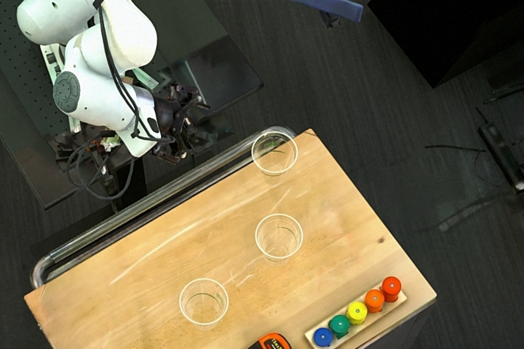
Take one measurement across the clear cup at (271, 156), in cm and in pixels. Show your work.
True size: about 10.4 cm
Edges: (260, 174), (286, 134)
Size in the image = sqrt((286 - 260)^2 + (174 - 134)^2) = 48 px
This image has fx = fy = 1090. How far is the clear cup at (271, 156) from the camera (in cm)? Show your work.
Distance from the camera = focal length * true size / size in the image = 1090 * 10.4 / 48 = 236.2 cm
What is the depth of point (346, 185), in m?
2.296
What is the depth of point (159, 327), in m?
2.174
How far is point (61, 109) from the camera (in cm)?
187.9
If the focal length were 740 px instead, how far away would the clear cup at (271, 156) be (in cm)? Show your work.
Distance from the camera = focal length * true size / size in the image = 740 * 10.4 / 48 = 160.3 cm
